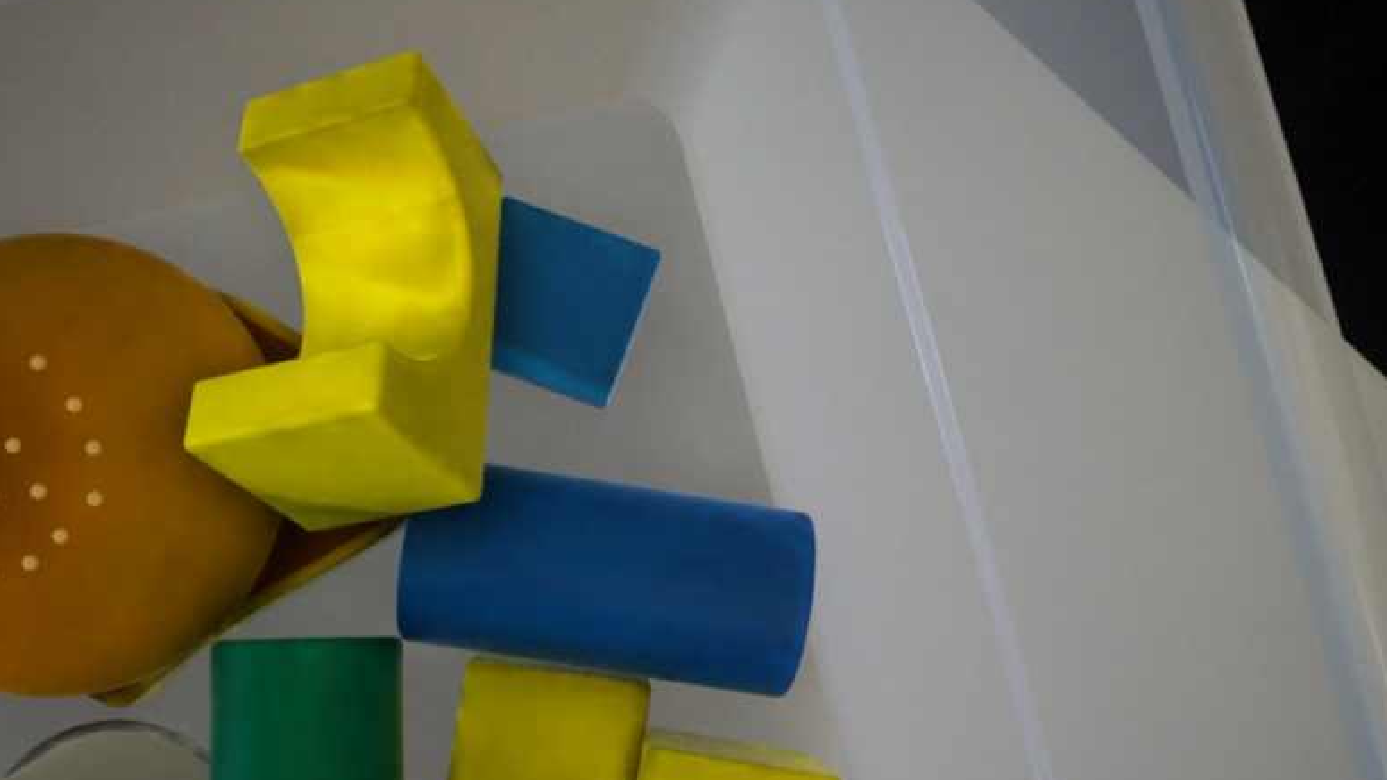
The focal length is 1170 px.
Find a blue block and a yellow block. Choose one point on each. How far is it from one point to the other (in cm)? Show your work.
Blue block: at (646, 571), depth ≈ 17.1 cm
Yellow block: at (403, 444), depth ≈ 15.1 cm
Difference across the image ≈ 3.6 cm
Depth difference = 17.1 − 15.1 = 2.0 cm
Distance = √(difference across the image² + depth difference²) = √(3.6² + 2.0²) = 4.1 cm
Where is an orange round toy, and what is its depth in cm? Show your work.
Pixel: (33, 364)
Edges: (17, 236), (66, 697)
Apparent size = √((66 − 17)² + (697 − 236)²) = 464 px
Physical size ≈ 7.0 cm
Distance = focal length × physical size ÷ apparent size = 1170 × 7.0 ÷ 464 = 17.7 cm
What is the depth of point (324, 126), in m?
0.168
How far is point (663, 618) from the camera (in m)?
0.171
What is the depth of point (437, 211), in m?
0.175
